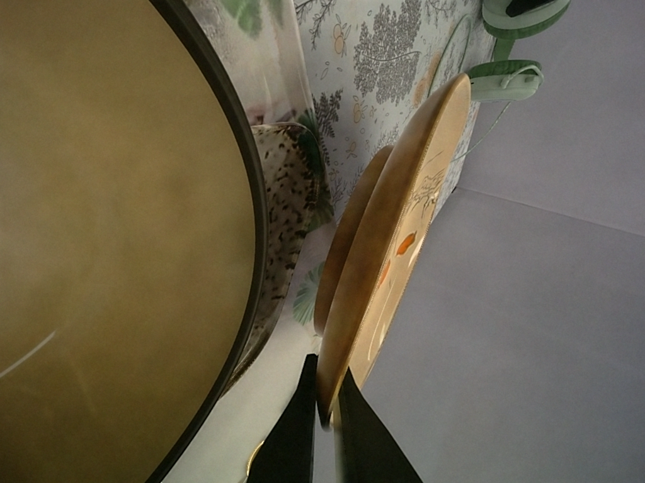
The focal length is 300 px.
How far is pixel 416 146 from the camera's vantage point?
102 mm

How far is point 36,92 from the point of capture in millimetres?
66

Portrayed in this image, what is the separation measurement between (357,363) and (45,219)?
19.6 centimetres

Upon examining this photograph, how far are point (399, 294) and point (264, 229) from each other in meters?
0.219

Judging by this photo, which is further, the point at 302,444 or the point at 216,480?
the point at 216,480

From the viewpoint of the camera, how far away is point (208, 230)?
86 mm

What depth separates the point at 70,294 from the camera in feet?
0.298

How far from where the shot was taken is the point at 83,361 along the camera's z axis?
3.61 inches

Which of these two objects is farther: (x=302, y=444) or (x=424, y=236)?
(x=424, y=236)

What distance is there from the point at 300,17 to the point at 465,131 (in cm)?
60.2

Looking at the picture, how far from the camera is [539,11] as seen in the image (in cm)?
36.4

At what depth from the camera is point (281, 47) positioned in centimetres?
13.4

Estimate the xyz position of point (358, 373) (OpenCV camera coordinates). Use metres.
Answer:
(0.026, 0.095, 0.217)

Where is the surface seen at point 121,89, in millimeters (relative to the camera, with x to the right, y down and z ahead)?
(-42, -32, 63)

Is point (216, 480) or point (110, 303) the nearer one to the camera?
point (110, 303)

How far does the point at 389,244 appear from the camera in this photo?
0.097 meters

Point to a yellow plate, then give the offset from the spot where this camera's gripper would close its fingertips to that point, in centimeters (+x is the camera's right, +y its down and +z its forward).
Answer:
(398, 190), offset (2.4, -8.5, -5.5)

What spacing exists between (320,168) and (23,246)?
0.133 metres
